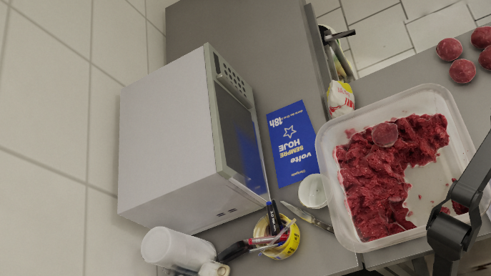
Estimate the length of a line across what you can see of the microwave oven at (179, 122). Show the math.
True span ≈ 53.4 cm
Edge pixels: (169, 63), (198, 232)
Span in pixels = √((198 − 169)² + (232 − 63)²) = 171 px
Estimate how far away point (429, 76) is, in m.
1.413
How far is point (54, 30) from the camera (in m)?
1.435
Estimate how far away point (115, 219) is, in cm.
139.0
